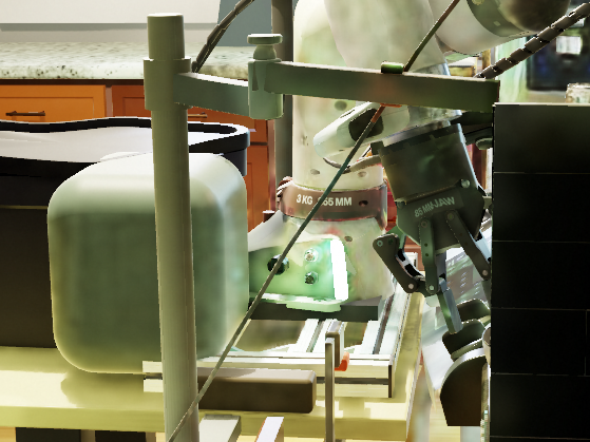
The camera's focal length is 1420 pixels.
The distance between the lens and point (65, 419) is 1.55 m.
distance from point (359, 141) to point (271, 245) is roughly 0.57 m
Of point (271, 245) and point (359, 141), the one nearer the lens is point (359, 141).
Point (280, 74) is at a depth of 1.16 m.
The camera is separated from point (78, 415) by 1.54 m.
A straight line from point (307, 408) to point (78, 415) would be 0.25 m long.
